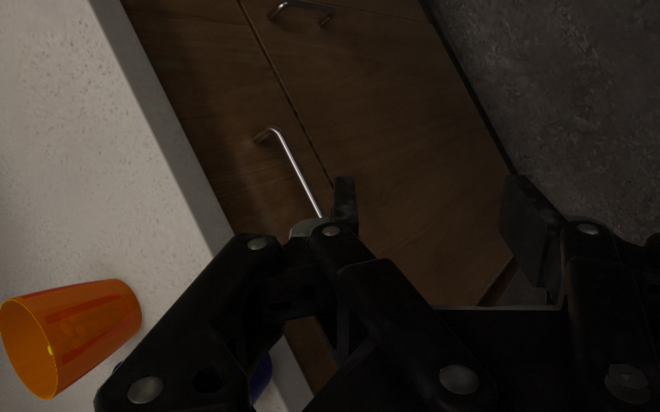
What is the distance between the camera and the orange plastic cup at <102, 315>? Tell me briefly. From the viewpoint of this photo, the orange plastic cup at <102, 315> is 367 mm away.
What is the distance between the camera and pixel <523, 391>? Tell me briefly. From the viewpoint of this photo, pixel <523, 391> is 79 mm away.
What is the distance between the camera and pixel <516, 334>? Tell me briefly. From the viewpoint of this photo, pixel <516, 334> is 92 mm away.
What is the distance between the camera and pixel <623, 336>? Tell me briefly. From the viewpoint of this photo, pixel <623, 336> is 81 mm away.
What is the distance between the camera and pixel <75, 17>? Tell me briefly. From the viewpoint of this photo, pixel <75, 17> is 358 mm away.
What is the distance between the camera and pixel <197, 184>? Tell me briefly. From the viewpoint of this photo, pixel <197, 184> is 354 mm away.
